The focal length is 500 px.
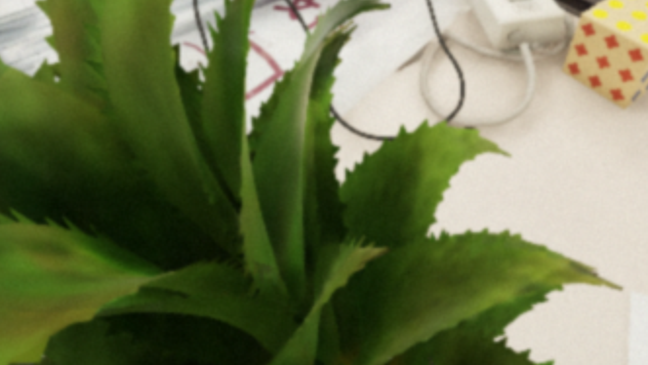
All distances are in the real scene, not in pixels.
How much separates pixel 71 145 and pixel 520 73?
1.303 ft

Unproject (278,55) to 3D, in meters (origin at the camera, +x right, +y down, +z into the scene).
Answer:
(-0.034, -0.099, 0.383)

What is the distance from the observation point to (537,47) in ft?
1.227

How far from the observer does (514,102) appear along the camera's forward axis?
372mm

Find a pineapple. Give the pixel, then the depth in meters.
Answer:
(14, 182), 0.046 meters

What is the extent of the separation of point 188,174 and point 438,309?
0.033 metres

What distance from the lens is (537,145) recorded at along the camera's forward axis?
0.347 metres

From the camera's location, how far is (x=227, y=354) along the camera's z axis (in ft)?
0.219

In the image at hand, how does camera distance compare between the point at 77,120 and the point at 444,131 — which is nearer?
the point at 77,120

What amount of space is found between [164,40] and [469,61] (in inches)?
15.89

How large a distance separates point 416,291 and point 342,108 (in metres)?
0.303

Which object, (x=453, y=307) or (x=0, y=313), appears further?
(x=453, y=307)

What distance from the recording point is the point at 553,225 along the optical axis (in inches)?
12.21

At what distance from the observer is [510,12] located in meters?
0.366

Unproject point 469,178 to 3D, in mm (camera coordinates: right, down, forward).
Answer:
(100, -4, 337)

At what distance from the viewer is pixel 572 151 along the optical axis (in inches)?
13.41

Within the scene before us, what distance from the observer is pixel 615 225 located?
0.305 meters
